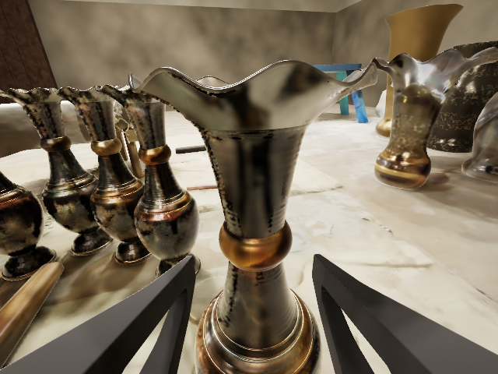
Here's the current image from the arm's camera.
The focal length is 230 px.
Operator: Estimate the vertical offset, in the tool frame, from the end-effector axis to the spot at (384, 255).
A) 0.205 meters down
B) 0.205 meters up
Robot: A)
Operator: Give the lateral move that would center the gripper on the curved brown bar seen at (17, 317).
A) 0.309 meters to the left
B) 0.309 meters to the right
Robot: A)
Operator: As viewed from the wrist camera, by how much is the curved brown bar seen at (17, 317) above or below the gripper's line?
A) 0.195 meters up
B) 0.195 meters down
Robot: B)
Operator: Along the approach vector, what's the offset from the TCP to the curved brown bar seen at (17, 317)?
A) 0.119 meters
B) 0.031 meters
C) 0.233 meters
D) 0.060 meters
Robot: A)
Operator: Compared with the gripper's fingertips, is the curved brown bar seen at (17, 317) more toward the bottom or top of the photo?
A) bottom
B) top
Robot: A)
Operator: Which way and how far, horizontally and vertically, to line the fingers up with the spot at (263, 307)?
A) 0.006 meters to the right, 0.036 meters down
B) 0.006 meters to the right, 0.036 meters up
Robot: A)
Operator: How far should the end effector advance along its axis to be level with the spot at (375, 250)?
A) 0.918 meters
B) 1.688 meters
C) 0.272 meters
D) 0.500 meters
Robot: C)
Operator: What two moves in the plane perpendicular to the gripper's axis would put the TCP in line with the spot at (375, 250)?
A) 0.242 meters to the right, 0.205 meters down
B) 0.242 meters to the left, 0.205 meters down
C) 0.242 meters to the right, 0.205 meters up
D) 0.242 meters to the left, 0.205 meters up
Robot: A)
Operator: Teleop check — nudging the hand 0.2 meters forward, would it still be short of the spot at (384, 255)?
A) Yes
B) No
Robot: A)
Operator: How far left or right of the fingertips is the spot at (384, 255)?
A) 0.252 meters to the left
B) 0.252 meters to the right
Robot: B)
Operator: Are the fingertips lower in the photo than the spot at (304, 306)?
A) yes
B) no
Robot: B)
